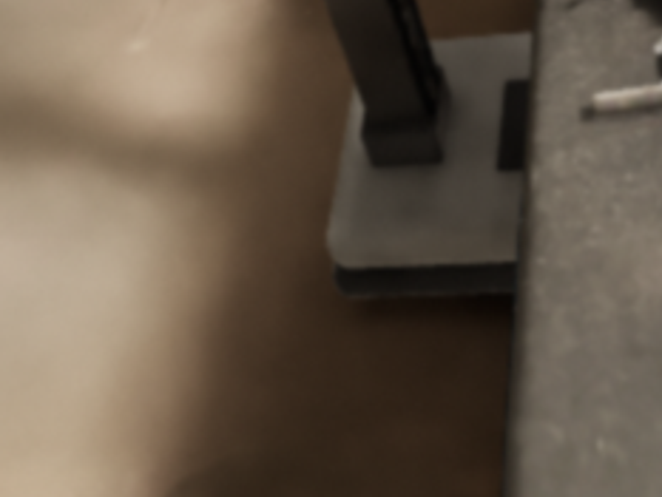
1. How far is point [231, 339] from me, looking through this camera?
approximately 2.76m
2. In this picture, how far from the camera is point [83, 390]?
approximately 2.78m
3. Which of point [572, 52] and point [598, 399] is at the greater distance from the camera?
point [572, 52]
